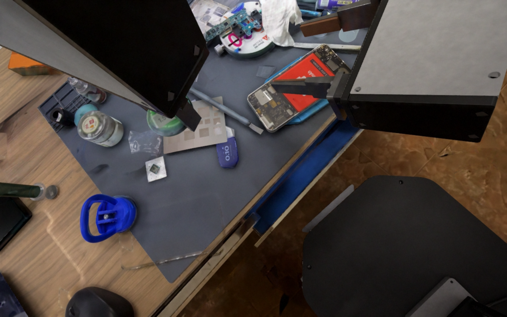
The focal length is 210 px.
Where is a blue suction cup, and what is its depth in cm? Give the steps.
Location: (108, 214)
Opposite edges: (80, 218), (136, 218)
Apparent span = 136 - 80 = 56 px
Actual span ≈ 7.4 cm
Distance = focal length · actual span / apparent span = 210 · 7.4 / 56 = 27.8 cm
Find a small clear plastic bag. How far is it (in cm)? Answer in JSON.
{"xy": [150, 142], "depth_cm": 33.1}
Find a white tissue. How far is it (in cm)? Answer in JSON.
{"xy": [277, 31], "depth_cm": 34.0}
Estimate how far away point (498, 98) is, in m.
0.98
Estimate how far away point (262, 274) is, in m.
0.95
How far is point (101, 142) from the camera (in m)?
0.34
